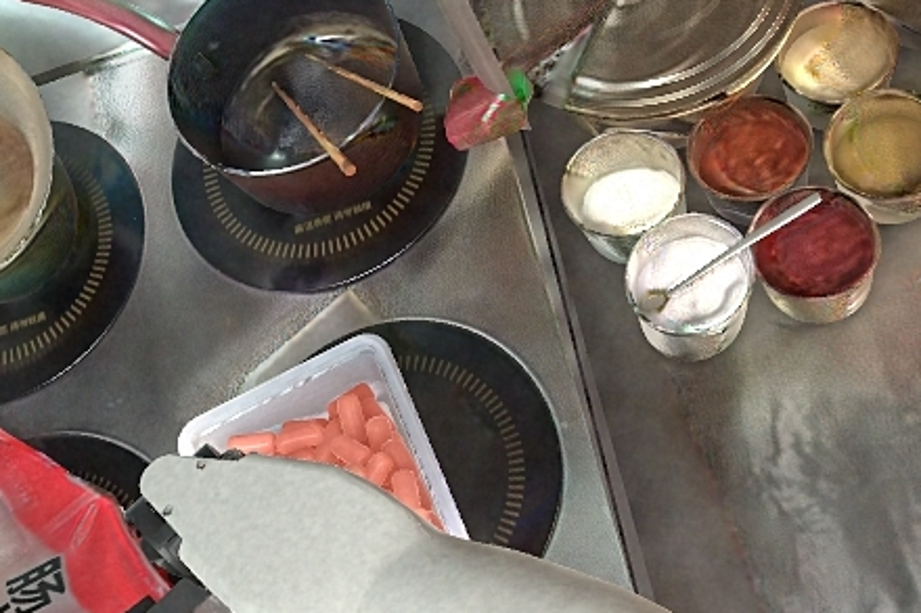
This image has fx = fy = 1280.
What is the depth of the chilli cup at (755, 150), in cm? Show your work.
Actual size ≈ 11.7 cm
Opposite edges: (701, 187), (805, 118)
Size in the image = √((805 - 701)² + (187 - 118)²) = 125 px
Depth = focal length · actual size / size in the image = 1280 · 11.7 / 125 = 119.8 cm
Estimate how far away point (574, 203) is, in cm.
123.4
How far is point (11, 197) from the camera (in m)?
1.15
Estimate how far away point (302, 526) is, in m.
0.65
